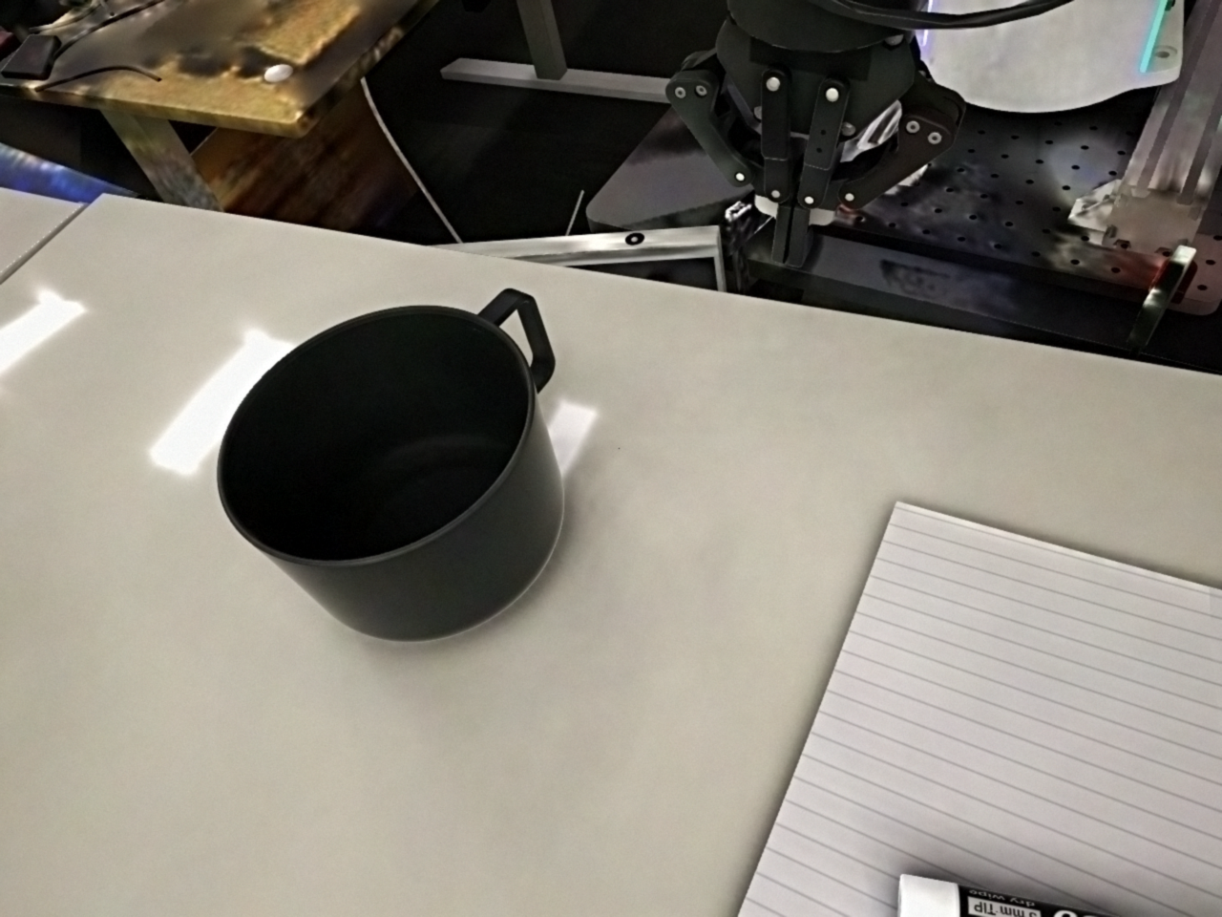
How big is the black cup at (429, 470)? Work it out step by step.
Actual span ~ 12.6 cm
Opposite edges: (222, 506), (553, 450)
Apparent span = sqrt((553 - 222)**2 + (506 - 450)**2) = 336 px
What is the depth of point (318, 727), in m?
0.363
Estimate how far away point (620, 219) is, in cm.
74.4
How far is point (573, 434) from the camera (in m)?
0.430
